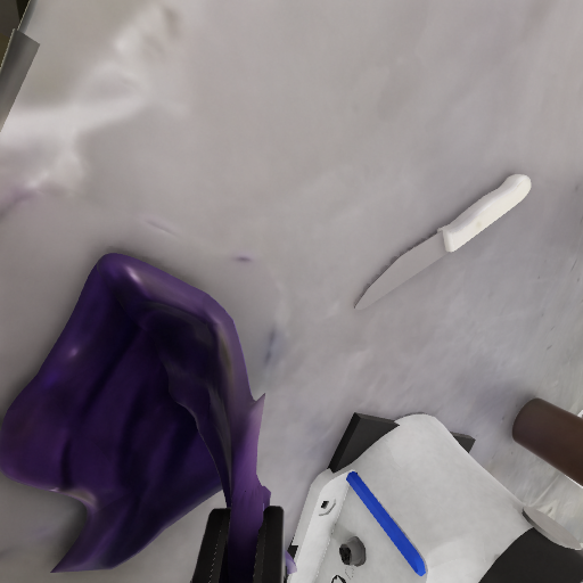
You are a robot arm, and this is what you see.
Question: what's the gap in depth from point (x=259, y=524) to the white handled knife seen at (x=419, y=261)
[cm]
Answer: around 17.2 cm

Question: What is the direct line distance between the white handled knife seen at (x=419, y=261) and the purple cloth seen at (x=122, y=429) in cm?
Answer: around 20.7 cm

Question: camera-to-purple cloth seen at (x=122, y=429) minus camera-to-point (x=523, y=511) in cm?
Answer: around -6.7 cm

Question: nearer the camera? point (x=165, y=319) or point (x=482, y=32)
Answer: point (x=165, y=319)

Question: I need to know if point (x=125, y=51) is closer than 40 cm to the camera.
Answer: yes

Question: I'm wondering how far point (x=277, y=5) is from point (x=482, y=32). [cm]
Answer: around 14.5 cm

